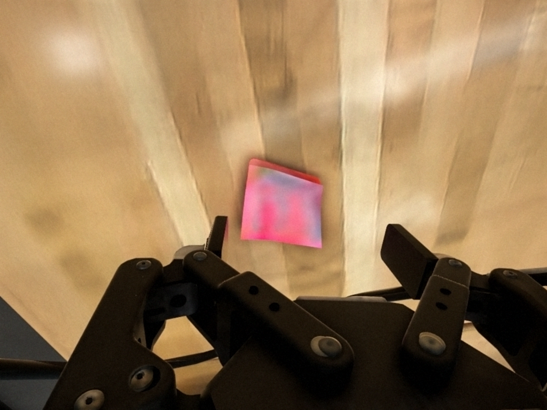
(1) Teleop here, how wide is the pink sticky notes so I can set the jaws? [inches]
Solution: About 2.2 inches.
(2) Guess how far the pink sticky notes is from the lens. [inches]
Solution: About 8.7 inches.
